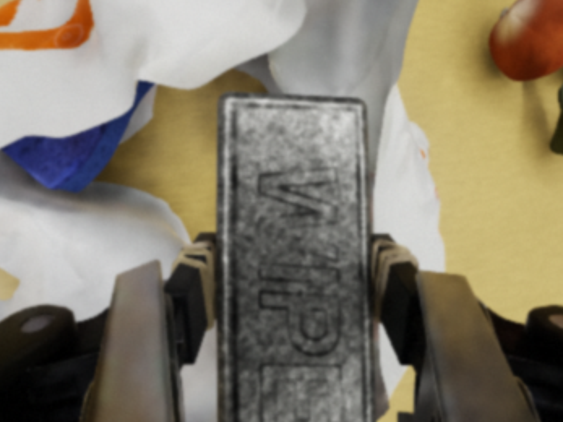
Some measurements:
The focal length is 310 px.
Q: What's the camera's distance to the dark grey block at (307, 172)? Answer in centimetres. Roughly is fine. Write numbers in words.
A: ten centimetres
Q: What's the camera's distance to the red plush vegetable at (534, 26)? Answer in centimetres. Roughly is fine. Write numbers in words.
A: twenty-five centimetres
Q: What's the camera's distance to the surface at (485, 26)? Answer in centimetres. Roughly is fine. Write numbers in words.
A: thirty-two centimetres
